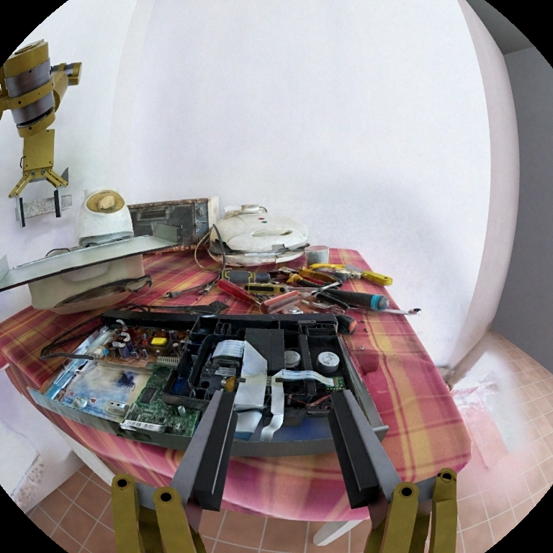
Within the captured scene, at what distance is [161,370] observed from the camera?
24.9cm

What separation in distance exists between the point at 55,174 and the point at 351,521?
940 mm

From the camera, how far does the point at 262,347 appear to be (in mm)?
251

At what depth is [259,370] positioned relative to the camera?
21.6 centimetres

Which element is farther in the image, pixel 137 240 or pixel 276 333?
pixel 137 240

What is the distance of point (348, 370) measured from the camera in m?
0.228

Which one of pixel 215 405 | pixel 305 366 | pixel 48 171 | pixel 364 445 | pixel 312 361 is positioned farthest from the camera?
pixel 48 171

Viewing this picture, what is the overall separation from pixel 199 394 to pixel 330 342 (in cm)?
16.9

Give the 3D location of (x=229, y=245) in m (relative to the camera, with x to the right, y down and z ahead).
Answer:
(-0.126, -0.084, 0.627)

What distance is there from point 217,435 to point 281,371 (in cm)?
13.1

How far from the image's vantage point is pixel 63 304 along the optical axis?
317 millimetres

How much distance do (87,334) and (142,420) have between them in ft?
0.810

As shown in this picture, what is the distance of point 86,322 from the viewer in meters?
0.325

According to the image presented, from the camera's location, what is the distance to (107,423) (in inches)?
5.76

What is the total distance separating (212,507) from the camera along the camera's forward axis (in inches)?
2.46

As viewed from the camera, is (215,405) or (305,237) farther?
(305,237)

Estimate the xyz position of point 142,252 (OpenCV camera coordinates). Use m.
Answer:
(-0.232, -0.042, 0.369)

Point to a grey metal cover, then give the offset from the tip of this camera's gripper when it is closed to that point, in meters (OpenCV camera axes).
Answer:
[69, 262], offset (-0.382, -0.103, 0.189)
